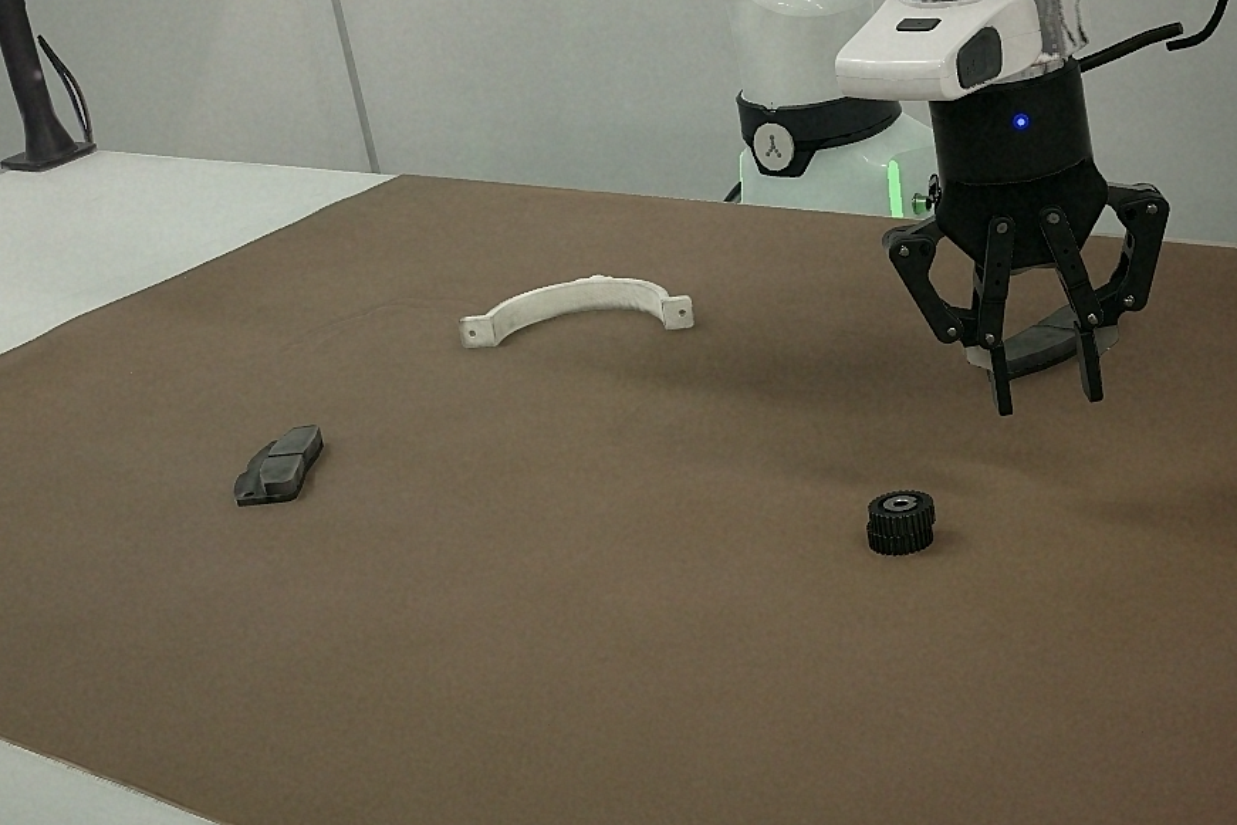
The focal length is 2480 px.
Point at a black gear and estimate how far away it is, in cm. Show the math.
Position in the image: (896, 518)
Edges: (869, 517), (934, 508)
Span in the image = sqrt((934 - 869)**2 + (517 - 508)**2) = 66 px
True span ~ 3.2 cm
Distance = focal length * true span / span in the image = 2480 * 3.2 / 66 = 120.2 cm
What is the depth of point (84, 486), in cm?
152.3
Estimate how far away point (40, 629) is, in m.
1.323
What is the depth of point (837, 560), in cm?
124.0
